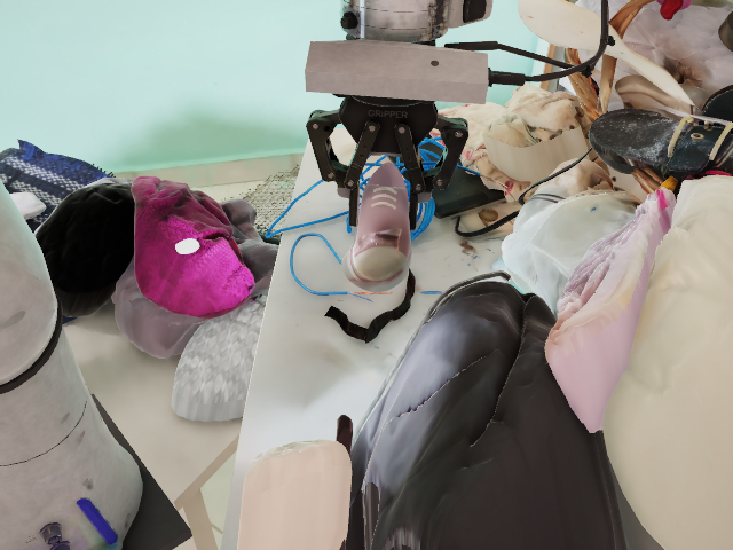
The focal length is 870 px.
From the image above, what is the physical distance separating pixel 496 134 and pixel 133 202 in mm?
652

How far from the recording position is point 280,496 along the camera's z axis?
0.512 metres

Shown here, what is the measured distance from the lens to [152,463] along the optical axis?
1.344 m

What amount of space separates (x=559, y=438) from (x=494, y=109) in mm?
748

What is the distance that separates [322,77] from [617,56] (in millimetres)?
360

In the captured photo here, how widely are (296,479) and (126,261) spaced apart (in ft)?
3.148

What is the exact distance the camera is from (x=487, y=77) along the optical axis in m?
0.625

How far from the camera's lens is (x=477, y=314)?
643 millimetres

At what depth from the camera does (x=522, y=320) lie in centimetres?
66.1

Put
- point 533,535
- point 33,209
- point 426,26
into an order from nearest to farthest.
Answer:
1. point 533,535
2. point 426,26
3. point 33,209

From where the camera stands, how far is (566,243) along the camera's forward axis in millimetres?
841

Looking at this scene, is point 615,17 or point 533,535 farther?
point 615,17

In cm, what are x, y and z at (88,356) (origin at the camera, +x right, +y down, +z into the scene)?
(-47.9, 14.1, 150.3)

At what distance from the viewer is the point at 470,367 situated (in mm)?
605

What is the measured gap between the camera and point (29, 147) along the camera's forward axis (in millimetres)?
1913

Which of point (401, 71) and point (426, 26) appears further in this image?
point (426, 26)

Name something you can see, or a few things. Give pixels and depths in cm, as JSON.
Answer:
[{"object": "black strip", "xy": [357, 329], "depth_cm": 96.5}, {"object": "magenta cloth", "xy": [176, 273], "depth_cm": 131.5}, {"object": "pale pink sneaker", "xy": [384, 217], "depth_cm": 76.0}, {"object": "black sandal", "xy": [660, 139], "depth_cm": 83.4}, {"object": "pink fabric", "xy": [578, 368], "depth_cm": 56.0}]

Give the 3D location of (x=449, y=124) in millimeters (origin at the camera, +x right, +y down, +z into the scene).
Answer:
(70, -128, 739)
